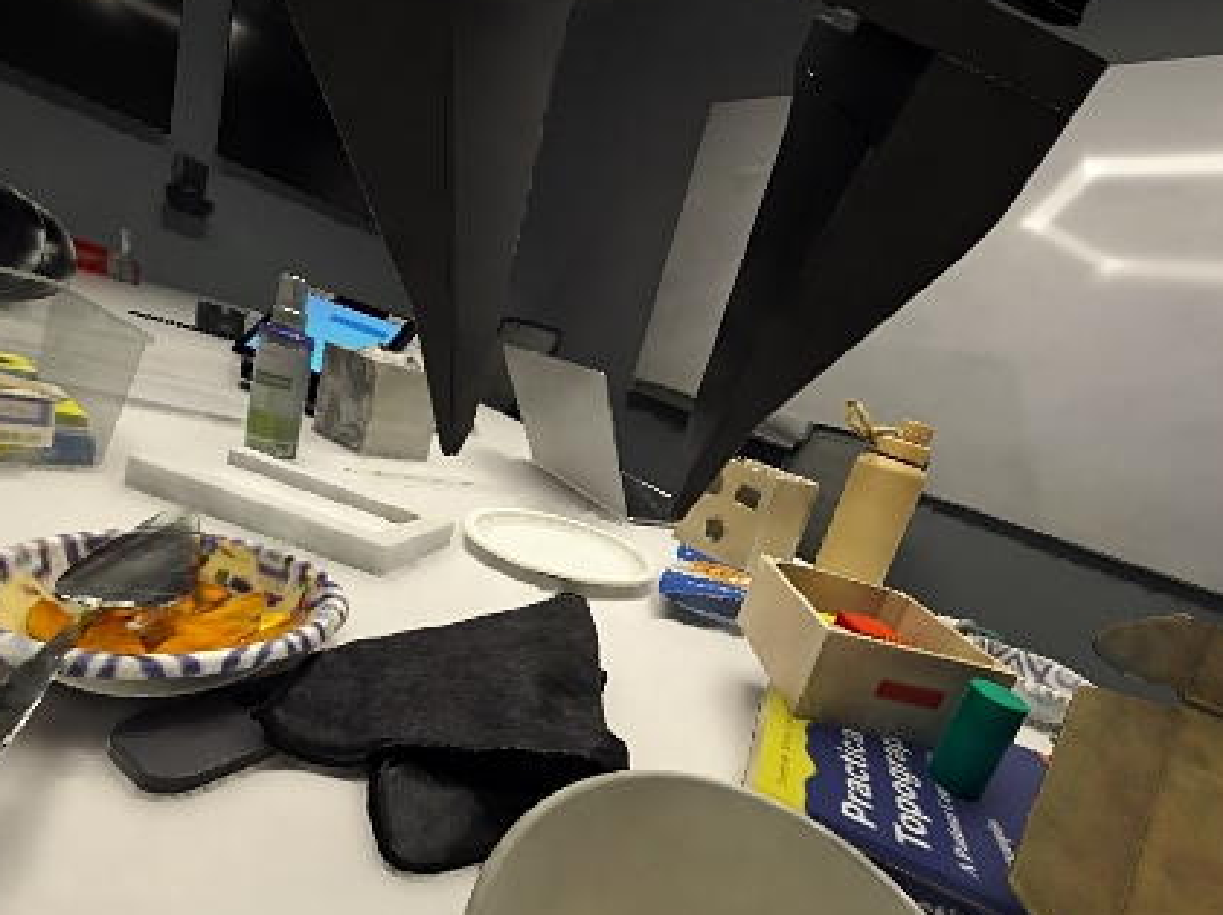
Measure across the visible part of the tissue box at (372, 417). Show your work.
Real size ≈ 12.8 cm
Edge pixels: (365, 455), (384, 360)
Size in the image = √((384 - 365)² + (455 - 360)²) = 97 px
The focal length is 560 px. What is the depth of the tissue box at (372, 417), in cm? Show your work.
Distance = focal length × real size / size in the image = 560 × 12.8 / 97 = 73.9 cm
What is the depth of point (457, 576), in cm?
47.7
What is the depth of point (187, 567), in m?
0.298
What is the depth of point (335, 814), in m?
0.224
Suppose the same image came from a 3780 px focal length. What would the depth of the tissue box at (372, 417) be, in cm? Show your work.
Distance = focal length × real size / size in the image = 3780 × 12.8 / 97 = 498.8 cm
